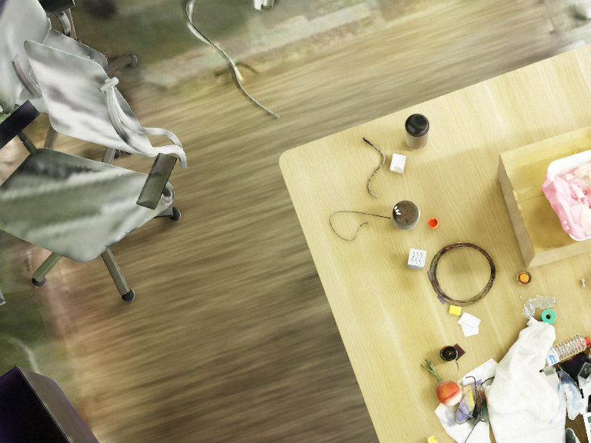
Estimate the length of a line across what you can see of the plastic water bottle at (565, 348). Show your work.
Actual size ≈ 14.5 cm
Opposite edges: (544, 358), (584, 340)
Apparent size = √((584 - 544)² + (358 - 340)²) = 44 px
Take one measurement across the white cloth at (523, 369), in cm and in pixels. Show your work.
Actual size ≈ 27.0 cm
Opposite edges: (523, 329), (523, 410)
Apparent size = 410 - 329 = 81 px
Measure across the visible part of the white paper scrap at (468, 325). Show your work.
Actual size ≈ 7.4 cm
Opposite edges: (458, 319), (477, 331)
Apparent size = √((477 - 458)² + (331 - 319)²) = 22 px
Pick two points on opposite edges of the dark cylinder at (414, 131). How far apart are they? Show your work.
Actual size ≈ 7.9 cm
Opposite edges: (405, 131), (429, 131)
Apparent size = 429 - 405 = 24 px
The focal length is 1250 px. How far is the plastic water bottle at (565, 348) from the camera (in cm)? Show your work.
Depth = focal length × actual size / apparent size = 1250 × 14.5 / 44 = 411.9 cm
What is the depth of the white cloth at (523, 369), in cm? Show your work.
Depth = focal length × actual size / apparent size = 1250 × 27.0 / 81 = 416.7 cm
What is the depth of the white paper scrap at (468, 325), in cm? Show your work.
Depth = focal length × actual size / apparent size = 1250 × 7.4 / 22 = 420.5 cm
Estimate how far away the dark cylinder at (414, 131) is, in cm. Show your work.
Depth = focal length × actual size / apparent size = 1250 × 7.9 / 24 = 411.5 cm
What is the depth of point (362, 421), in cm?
487.6
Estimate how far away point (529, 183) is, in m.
4.050
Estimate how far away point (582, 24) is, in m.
5.164
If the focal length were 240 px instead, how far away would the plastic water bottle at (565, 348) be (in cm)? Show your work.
Depth = focal length × actual size / apparent size = 240 × 14.5 / 44 = 79.1 cm
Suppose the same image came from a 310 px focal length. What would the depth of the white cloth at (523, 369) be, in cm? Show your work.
Depth = focal length × actual size / apparent size = 310 × 27.0 / 81 = 103.3 cm
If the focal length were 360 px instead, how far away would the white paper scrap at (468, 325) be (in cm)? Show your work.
Depth = focal length × actual size / apparent size = 360 × 7.4 / 22 = 121.1 cm
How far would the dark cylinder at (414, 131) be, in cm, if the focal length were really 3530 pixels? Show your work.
Depth = focal length × actual size / apparent size = 3530 × 7.9 / 24 = 1162.0 cm
